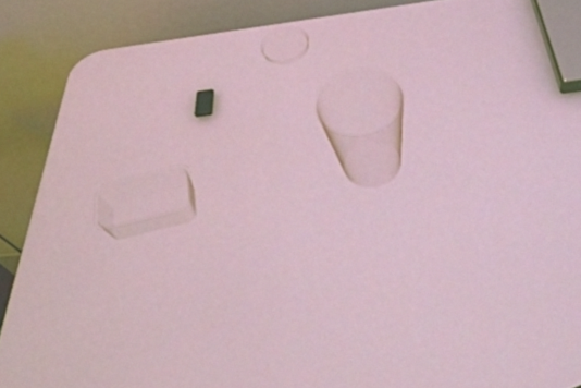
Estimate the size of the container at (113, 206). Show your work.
Actual span ≈ 9.6 cm
Edge pixels: (93, 215), (194, 190)
Span in the image = √((194 - 93)² + (215 - 190)²) = 104 px
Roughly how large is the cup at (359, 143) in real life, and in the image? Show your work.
Actual span ≈ 11.0 cm
Edge pixels: (359, 66), (359, 186)
Span in the image = 186 - 66 = 120 px
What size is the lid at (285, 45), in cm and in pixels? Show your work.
Actual span ≈ 5.5 cm
Edge pixels: (260, 45), (308, 45)
Span in the image = 308 - 260 = 48 px
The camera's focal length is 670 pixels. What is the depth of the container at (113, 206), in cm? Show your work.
Distance = focal length · actual span / span in the image = 670 · 9.6 / 104 = 61.8 cm
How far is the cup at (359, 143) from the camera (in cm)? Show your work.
Distance = focal length · actual span / span in the image = 670 · 11.0 / 120 = 61.4 cm
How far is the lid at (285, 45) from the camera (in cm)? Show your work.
Distance = focal length · actual span / span in the image = 670 · 5.5 / 48 = 76.8 cm
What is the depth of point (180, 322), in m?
0.578
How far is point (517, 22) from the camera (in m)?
0.731
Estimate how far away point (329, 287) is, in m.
0.578
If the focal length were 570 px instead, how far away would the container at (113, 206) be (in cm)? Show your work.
Distance = focal length · actual span / span in the image = 570 · 9.6 / 104 = 52.6 cm
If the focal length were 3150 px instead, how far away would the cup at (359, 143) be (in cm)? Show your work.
Distance = focal length · actual span / span in the image = 3150 · 11.0 / 120 = 288.8 cm
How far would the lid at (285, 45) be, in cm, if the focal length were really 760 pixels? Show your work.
Distance = focal length · actual span / span in the image = 760 · 5.5 / 48 = 87.1 cm
